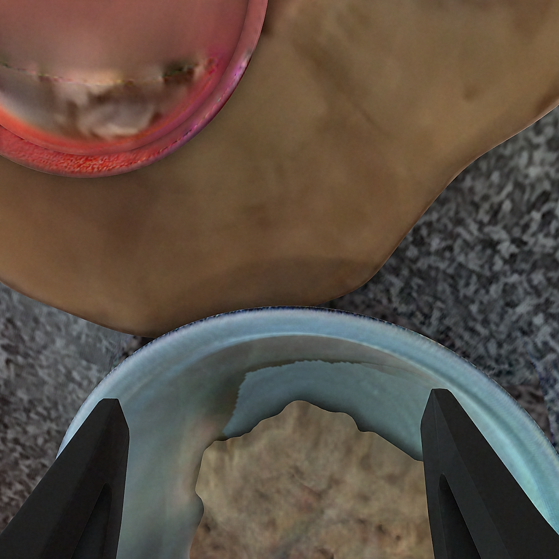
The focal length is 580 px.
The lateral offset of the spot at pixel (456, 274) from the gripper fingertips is 11 centimetres to the right.
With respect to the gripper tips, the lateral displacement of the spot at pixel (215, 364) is 4 centimetres to the left.
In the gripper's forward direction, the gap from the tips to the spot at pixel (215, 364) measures 15 centimetres.
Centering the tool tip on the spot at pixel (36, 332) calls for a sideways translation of 17 centimetres to the left.
